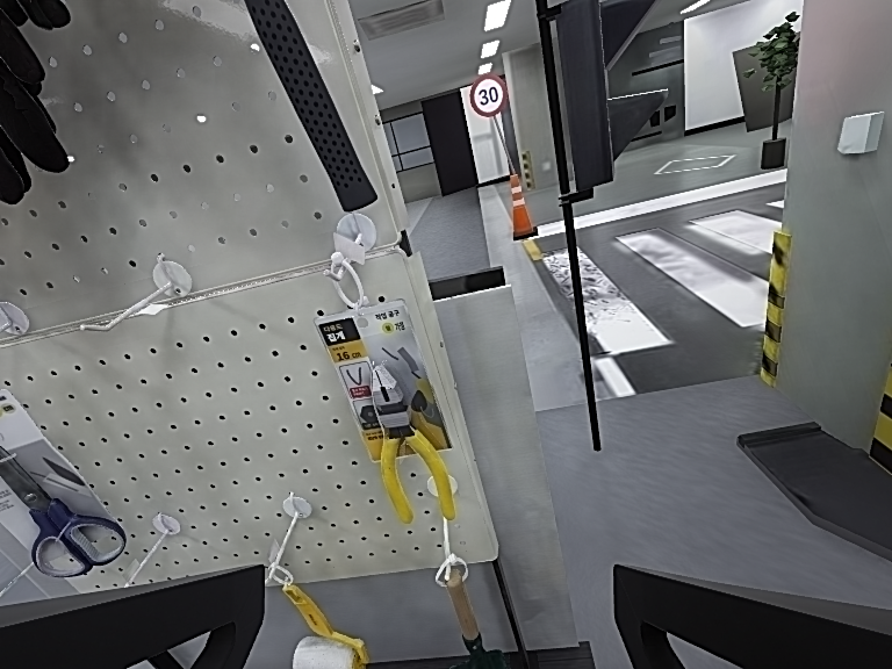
Gripper needs to go left or right to reach the hammer @ (297, 74)?
Horizontally, the hammer @ (297, 74) is offset from the gripper to the left.
Determine the lateral and vertical displacement of the end effector required to align it with the green trowel @ (480, 660) in the gripper frame.
The lateral and vertical move bringing the gripper in line with the green trowel @ (480, 660) is 39 millimetres right and 272 millimetres down.
distance left right from fingers to the yellow pliers @ (408, 397)?
The side-to-side move that centers the gripper on the yellow pliers @ (408, 397) is 27 millimetres left.
